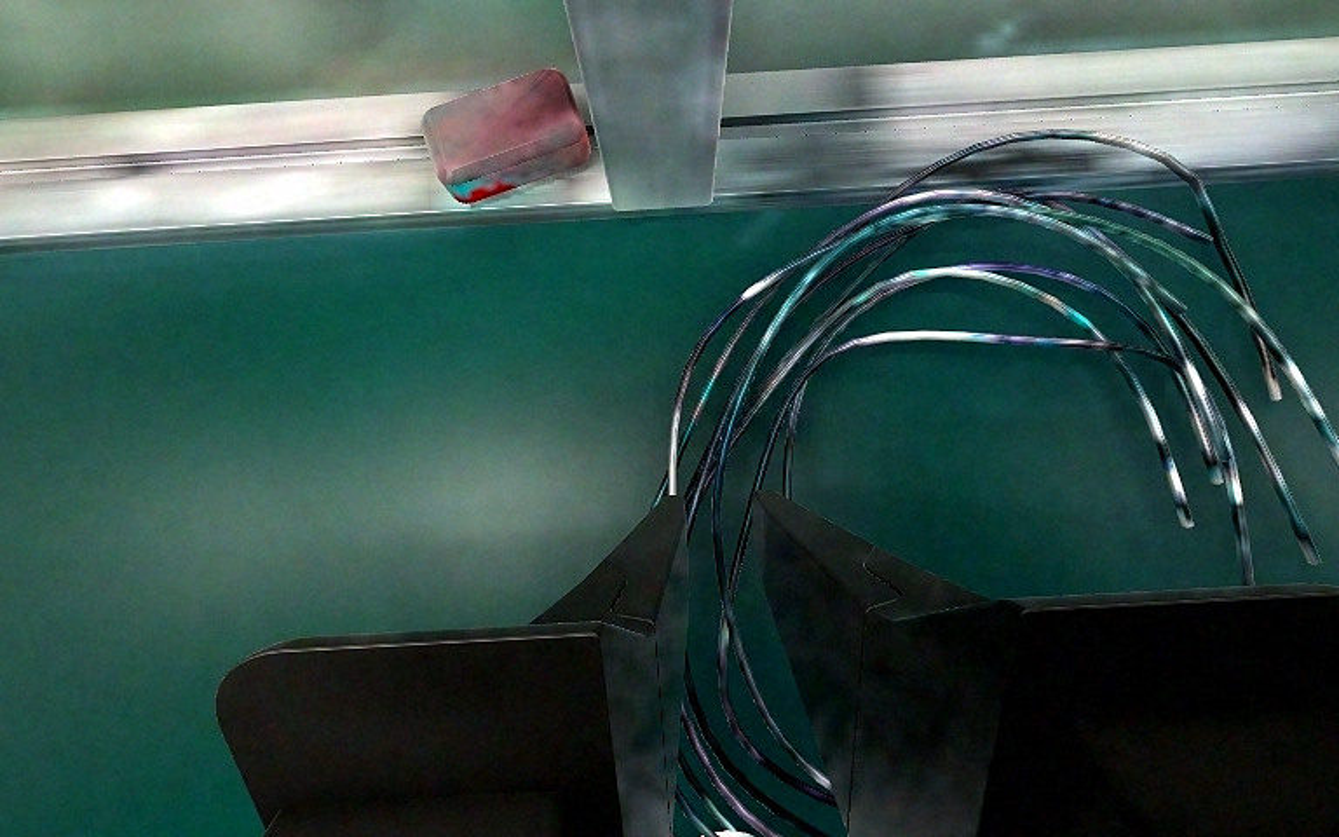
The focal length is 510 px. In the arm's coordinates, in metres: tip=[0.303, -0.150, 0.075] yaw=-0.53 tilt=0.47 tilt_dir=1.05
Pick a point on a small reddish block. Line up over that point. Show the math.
Small reddish block: at (546, 121)
Going straight down, the gripper lands at: (715, 514)
Error right in the image ≈ -0.036 m
Error up in the image ≈ 0.102 m
Image right, in the arm's axes = (cos(yaw), sin(yaw)) = (cos(-0.53), sin(-0.53)) = (0.863, -0.506)
Image up, in the arm's axes = (-sin(yaw), cos(yaw)) = (0.506, 0.863)
Move = error right · image right + error up · image up = -0.036 · (0.863, -0.506) + 0.102 · (0.506, 0.863) = (0.021, 0.106) m
New position = tip + move = (0.303, -0.150) + (0.021, 0.106) = (0.324, -0.044) m
Length of the move = √(0.021² + 0.106²) = 0.108 m
Lined up before the move (within 0.02 m)? 0.108 ≥ 0.02, so no
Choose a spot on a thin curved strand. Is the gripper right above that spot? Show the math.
Thin curved strand: at (1313, 405)
Going straight down, the gripper lands at: (715, 514)
Error right in the image ≈ 0.138 m
Error up in the image ≈ 0.017 m
Image right, in the arm's axes = (cos(yaw), sin(yaw)) = (cos(-0.53), sin(-0.53)) = (0.863, -0.506)
Image up, in the arm's axes = (-sin(yaw), cos(yaw)) = (0.506, 0.863)
Move = error right · image right + error up · image up = 0.138 · (0.863, -0.506) + 0.017 · (0.506, 0.863) = (0.128, -0.055) m
New position = tip + move = (0.303, -0.150) + (0.128, -0.055) = (0.431, -0.205) m
Length of the move = √(0.128² + (-0.055)²) = 0.139 m
Lined up (within 0.02 m)? 0.139 ≥ 0.02, so no
